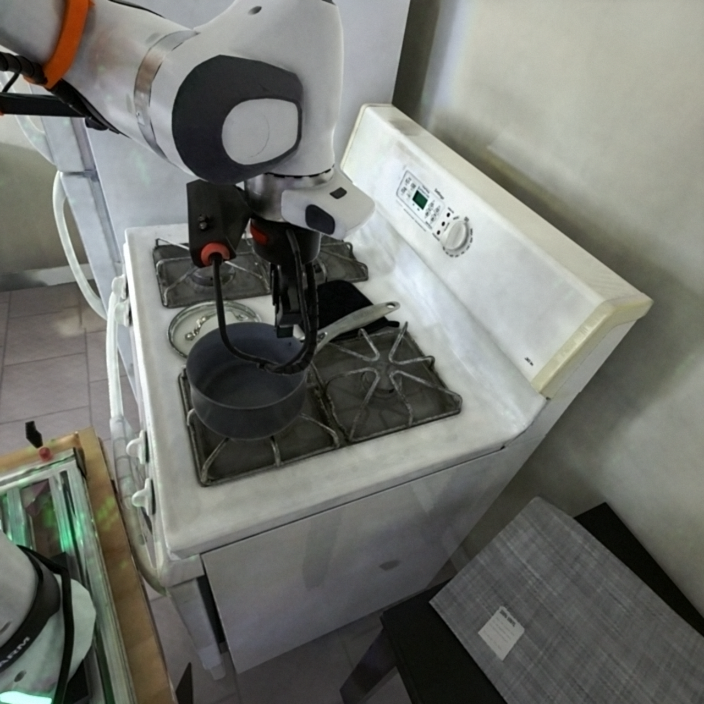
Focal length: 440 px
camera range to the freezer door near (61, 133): 85 centimeters
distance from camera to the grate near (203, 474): 59 centimeters
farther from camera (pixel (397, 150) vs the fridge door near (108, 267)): the fridge door near (108, 267)
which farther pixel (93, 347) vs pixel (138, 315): pixel (93, 347)
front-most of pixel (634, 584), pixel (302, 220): pixel (302, 220)
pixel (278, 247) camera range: 45 centimeters
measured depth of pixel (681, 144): 63 centimeters
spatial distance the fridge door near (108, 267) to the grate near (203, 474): 73 centimeters
